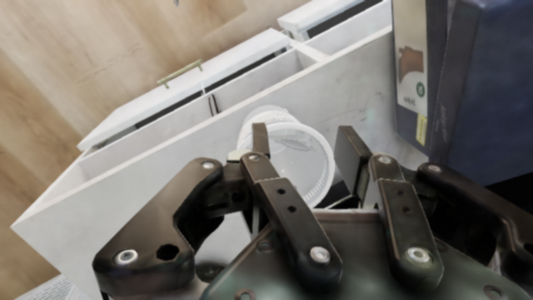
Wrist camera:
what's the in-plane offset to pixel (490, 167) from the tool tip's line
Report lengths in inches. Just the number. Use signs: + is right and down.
(+10.9, +5.2)
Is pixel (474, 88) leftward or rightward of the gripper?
right
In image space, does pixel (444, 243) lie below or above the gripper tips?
below
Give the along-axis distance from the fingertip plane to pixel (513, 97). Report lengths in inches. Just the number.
5.2
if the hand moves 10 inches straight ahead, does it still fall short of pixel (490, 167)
no
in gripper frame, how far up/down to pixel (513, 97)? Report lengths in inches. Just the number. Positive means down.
+1.0
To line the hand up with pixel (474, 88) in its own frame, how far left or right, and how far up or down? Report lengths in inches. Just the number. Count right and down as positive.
(+7.4, +0.5)
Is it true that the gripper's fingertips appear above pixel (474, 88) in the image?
no
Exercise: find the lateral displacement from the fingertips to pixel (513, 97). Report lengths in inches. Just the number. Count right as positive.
+9.4
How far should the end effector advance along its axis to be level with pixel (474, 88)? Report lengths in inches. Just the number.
4.9
